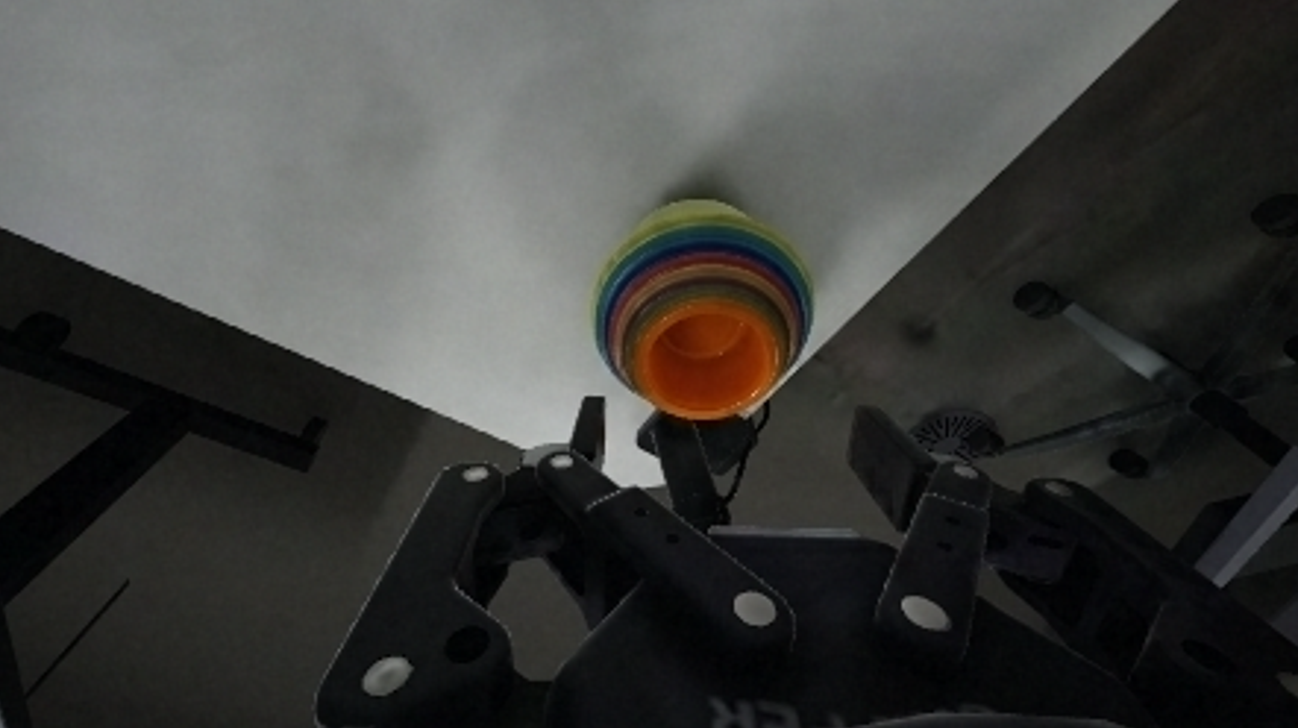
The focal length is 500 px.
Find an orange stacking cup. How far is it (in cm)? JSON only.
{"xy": [726, 356], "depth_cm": 20.2}
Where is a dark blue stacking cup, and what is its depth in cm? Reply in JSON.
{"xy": [624, 286], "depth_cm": 17.4}
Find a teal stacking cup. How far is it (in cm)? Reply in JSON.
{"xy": [709, 230], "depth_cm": 16.6}
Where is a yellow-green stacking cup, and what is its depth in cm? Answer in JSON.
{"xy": [671, 224], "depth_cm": 17.0}
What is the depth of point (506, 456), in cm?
118.5
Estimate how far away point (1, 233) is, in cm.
86.4
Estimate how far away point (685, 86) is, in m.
0.187
